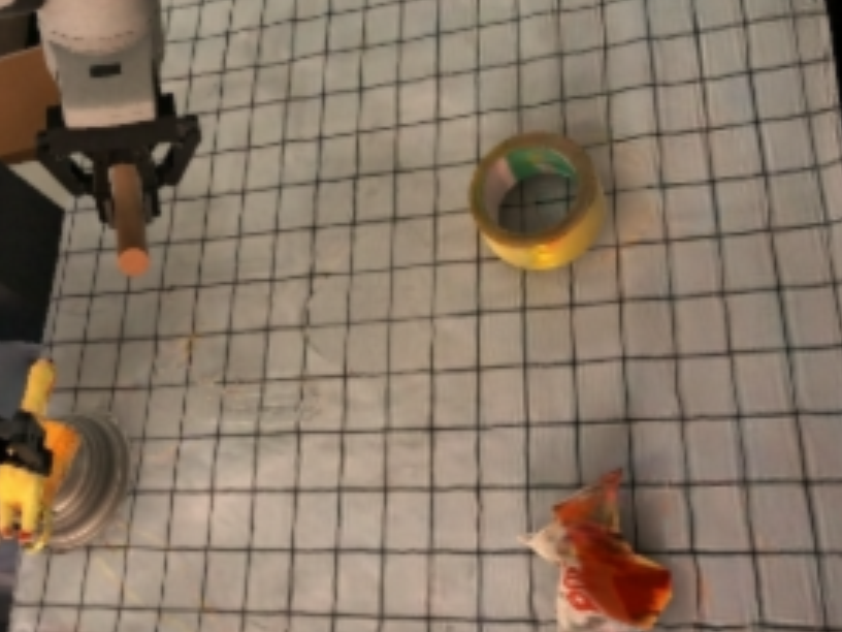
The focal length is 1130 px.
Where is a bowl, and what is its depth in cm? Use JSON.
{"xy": [103, 447], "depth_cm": 99.0}
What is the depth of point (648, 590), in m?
0.76
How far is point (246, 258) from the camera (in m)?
1.05
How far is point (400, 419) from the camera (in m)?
0.92
